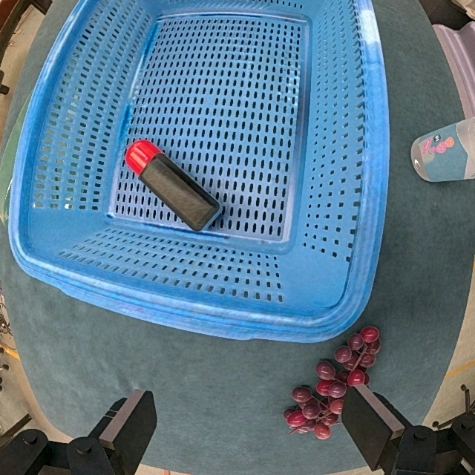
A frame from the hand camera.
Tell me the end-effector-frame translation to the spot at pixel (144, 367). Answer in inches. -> 5 inches to the left, 3 inches down and 6 inches forward
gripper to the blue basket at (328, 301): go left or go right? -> Right
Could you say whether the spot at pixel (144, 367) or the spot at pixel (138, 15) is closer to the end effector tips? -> The spot at pixel (144, 367)
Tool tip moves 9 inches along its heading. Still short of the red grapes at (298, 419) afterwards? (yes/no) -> No
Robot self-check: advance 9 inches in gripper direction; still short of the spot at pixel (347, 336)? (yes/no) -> No
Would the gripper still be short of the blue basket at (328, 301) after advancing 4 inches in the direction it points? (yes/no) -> No
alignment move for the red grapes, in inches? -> 2 inches to the right and 5 inches down
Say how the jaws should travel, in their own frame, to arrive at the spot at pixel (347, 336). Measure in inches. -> 4 inches to the right, 1 inch down and 5 inches forward
